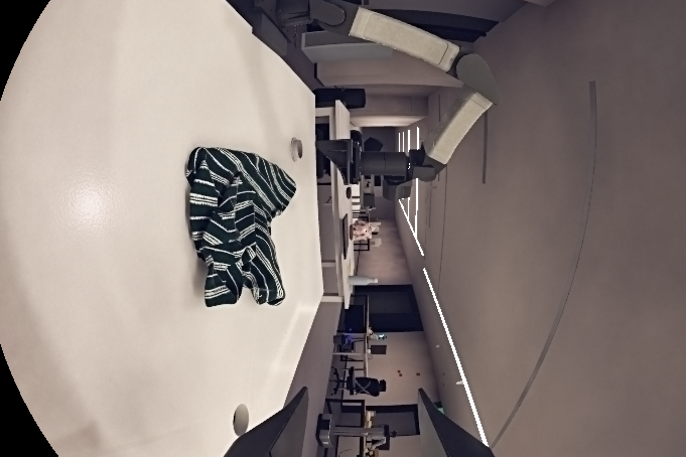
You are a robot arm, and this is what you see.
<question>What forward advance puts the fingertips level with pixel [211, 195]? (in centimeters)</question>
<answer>About 8.7 cm</answer>
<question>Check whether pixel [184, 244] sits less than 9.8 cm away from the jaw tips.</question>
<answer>No</answer>
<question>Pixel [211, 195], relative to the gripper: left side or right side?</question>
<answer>Left</answer>
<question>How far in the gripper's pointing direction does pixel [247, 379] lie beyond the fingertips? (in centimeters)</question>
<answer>About 17.4 cm</answer>
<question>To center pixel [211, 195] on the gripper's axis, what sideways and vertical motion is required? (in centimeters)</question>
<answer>Left 16.7 cm / up 15.2 cm</answer>
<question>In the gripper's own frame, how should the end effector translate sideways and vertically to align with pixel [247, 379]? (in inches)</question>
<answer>Left 7.0 in / down 4.1 in</answer>
